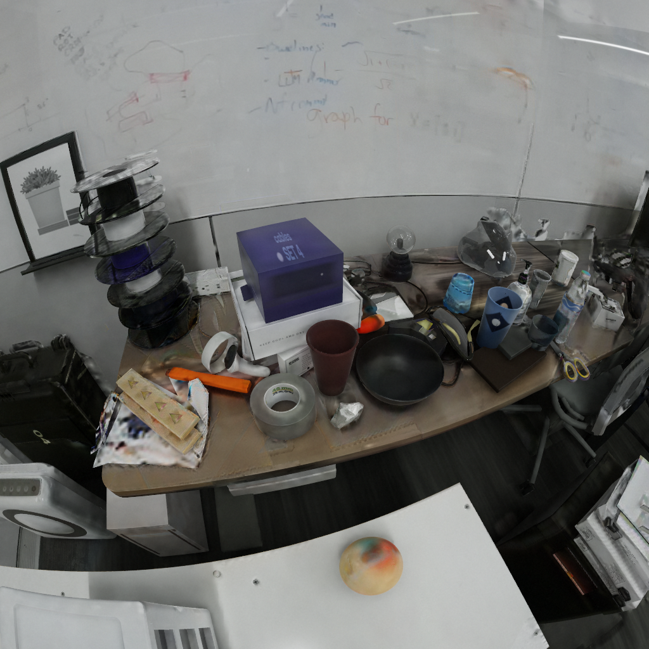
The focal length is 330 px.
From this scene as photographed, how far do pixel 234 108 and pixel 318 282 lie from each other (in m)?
0.519

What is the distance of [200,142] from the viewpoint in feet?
2.333

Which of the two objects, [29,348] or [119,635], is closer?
[119,635]

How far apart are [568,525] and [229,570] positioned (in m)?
0.815

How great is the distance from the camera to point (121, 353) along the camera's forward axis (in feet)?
3.466

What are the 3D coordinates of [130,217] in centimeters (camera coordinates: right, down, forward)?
(-39.1, -21.5, 56.5)

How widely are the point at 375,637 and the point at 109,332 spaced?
1.136 m

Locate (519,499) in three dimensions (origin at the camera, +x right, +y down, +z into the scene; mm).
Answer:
(806, 725, 1074)

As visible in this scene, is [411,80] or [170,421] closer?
[170,421]

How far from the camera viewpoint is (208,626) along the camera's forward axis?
254mm

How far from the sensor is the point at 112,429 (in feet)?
1.800

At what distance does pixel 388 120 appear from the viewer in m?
0.787

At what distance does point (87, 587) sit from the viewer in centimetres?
26.7

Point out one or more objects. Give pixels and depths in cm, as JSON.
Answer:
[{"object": "round black container", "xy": [401, 380], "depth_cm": 65.5}, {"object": "purple box", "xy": [296, 267], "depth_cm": 53.0}, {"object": "filament spool", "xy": [129, 198], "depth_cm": 55.1}, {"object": "blue cup", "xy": [506, 300], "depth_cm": 68.6}]

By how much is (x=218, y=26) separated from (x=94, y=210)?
0.515 metres

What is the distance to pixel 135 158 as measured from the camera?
68.1cm

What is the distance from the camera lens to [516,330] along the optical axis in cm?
73.1

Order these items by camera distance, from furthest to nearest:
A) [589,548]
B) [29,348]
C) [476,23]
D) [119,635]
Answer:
1. [29,348]
2. [476,23]
3. [589,548]
4. [119,635]
